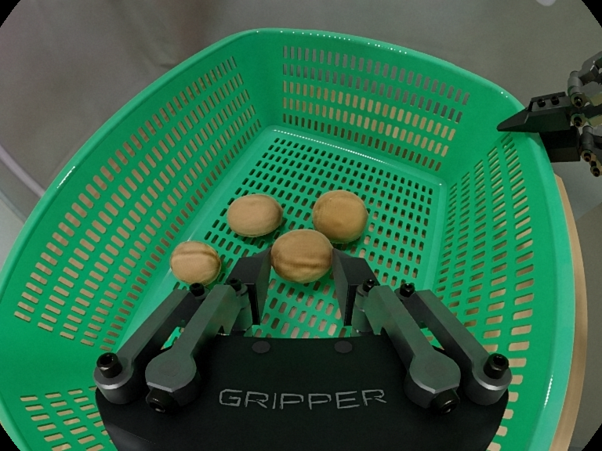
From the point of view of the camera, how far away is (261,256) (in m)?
0.12

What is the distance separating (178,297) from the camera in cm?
6.3

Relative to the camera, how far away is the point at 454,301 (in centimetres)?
12.3

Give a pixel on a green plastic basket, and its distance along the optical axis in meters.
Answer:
(553, 257), 0.063 meters

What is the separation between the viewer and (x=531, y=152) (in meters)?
0.09

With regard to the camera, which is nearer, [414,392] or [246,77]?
[414,392]

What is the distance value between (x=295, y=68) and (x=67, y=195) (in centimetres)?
19.7

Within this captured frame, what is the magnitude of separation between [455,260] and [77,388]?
0.26 metres

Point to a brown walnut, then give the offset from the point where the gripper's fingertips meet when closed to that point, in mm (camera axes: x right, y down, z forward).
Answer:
(206, 261), offset (-60, 8, -3)

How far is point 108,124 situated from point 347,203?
0.16 m

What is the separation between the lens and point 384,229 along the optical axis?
0.18m

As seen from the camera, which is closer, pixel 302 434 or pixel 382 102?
pixel 302 434

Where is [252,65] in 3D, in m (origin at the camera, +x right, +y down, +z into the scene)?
(-0.044, -0.147, 0.192)

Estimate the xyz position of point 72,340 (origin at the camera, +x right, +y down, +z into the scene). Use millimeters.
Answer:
(-147, 74, 99)

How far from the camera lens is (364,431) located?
32mm

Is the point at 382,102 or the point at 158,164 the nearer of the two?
the point at 158,164

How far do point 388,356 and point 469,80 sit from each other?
195 millimetres

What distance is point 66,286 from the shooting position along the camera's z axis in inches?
3.79

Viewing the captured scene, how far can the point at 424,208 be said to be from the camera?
0.19 metres
